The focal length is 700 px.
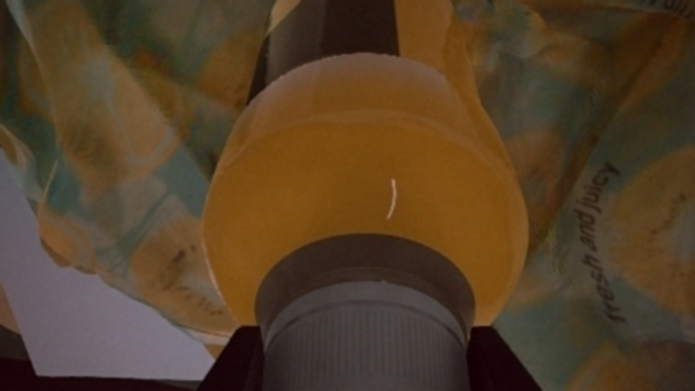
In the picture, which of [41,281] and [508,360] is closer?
[508,360]

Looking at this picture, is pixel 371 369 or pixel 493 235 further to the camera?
pixel 493 235

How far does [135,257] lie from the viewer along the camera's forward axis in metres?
0.20

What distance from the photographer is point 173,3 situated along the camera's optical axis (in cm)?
20.8

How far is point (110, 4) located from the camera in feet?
0.62

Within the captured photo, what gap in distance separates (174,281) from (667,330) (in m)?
0.14

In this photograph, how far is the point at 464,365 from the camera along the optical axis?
10.0 cm

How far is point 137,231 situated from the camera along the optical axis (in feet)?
0.64

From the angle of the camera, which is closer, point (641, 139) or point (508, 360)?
point (508, 360)

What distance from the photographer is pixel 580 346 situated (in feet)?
0.65

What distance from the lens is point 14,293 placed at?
304 millimetres

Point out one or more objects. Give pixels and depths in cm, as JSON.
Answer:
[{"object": "orange juice bottle", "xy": [341, 174], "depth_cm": 10.6}]

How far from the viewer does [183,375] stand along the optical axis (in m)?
0.34

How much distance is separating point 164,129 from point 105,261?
0.139ft

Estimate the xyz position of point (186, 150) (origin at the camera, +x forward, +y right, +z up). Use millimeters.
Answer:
(184, -43, 12)

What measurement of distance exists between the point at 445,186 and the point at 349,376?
0.113 feet

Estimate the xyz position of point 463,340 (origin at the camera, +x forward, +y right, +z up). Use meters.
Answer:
(0.105, 0.017, -0.022)

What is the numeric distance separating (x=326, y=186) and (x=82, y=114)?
0.344 feet
